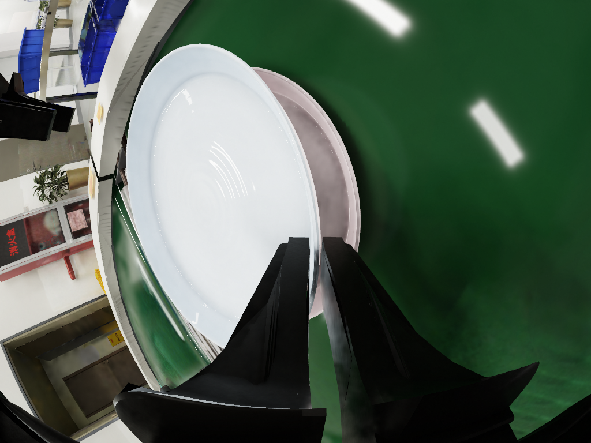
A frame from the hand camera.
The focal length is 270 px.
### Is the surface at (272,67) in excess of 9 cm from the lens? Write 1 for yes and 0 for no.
1

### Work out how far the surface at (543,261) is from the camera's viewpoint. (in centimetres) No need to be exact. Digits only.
9

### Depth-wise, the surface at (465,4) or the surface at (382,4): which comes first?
surface at (465,4)

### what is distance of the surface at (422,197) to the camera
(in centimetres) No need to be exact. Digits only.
12

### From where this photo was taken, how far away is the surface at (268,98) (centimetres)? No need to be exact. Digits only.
9

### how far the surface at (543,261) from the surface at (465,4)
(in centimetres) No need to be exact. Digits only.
13

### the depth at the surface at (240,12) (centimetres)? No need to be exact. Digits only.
15

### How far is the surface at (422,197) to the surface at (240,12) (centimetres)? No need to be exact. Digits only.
18

